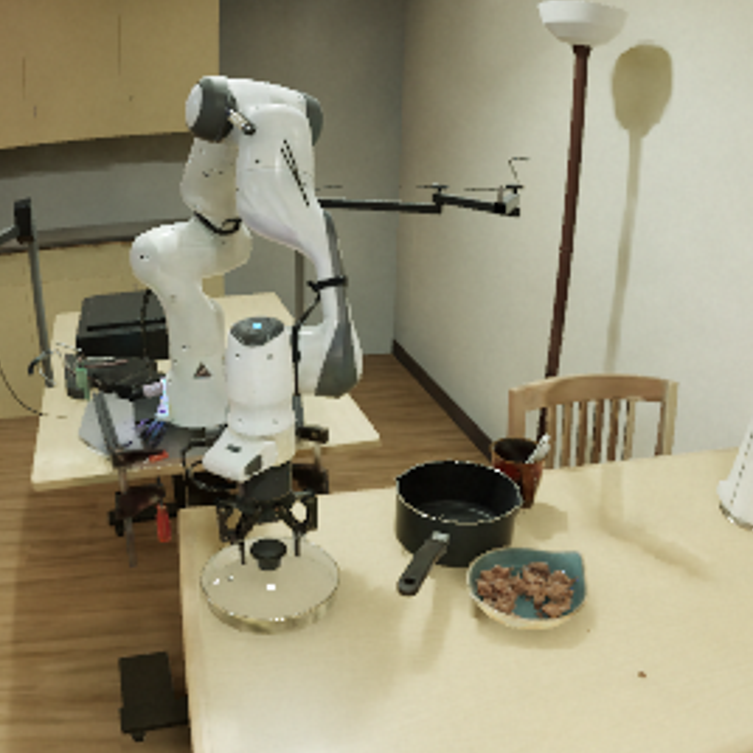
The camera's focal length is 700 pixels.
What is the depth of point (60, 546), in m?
2.378
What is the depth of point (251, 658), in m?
0.890
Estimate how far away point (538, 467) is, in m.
1.187
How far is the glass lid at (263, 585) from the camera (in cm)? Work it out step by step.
Physical span ≈ 19.4 cm
Opposite edges: (202, 585), (336, 585)
Span in the image = 336 - 202 = 134 px
Distance from the camera = focal length · physical span / span in the image = 700 · 19.4 / 134 = 101.3 cm
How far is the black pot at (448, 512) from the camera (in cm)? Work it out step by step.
Physical span ≈ 19.4 cm
Opposite edges: (393, 529), (514, 529)
Span in the image = 514 - 393 = 121 px
Distance from the camera = focal length · physical span / span in the image = 700 · 19.4 / 121 = 112.2 cm
